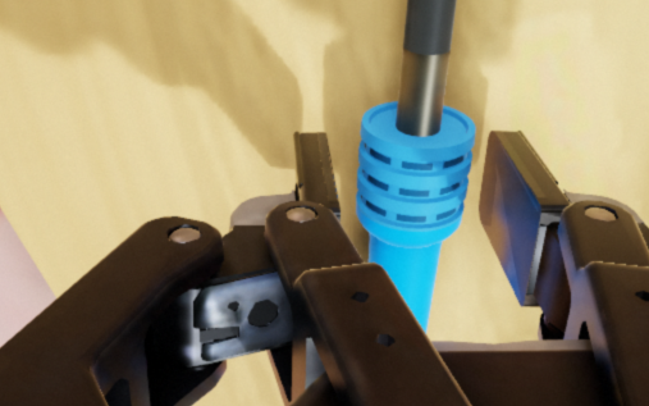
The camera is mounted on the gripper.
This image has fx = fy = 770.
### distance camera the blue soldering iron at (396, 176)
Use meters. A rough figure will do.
0.16 m

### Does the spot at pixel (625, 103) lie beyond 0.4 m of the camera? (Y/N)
N

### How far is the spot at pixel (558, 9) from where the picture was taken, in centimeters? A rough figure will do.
17 cm

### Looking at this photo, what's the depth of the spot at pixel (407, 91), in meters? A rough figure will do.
0.16 m

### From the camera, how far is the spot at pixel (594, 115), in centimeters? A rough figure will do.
18 cm

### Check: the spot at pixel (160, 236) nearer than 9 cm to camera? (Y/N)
N

